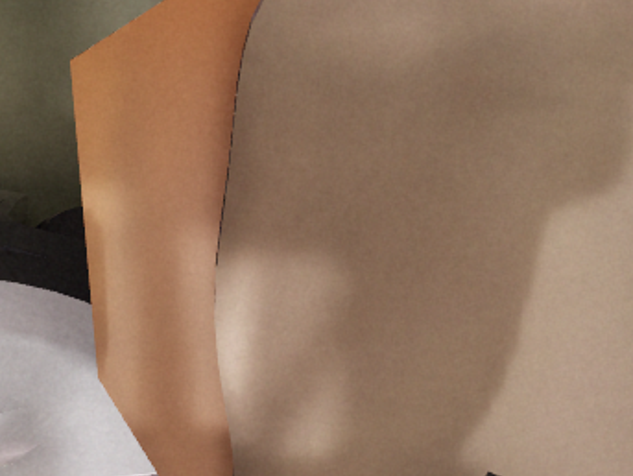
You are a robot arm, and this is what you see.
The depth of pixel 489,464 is 13.0 cm.
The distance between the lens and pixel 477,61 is 9.6 cm.
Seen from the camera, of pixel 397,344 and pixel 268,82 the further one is pixel 397,344.
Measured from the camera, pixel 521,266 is 11.2 cm away.
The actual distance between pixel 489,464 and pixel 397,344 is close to 2.8 cm.
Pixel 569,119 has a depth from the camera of 10.2 cm.
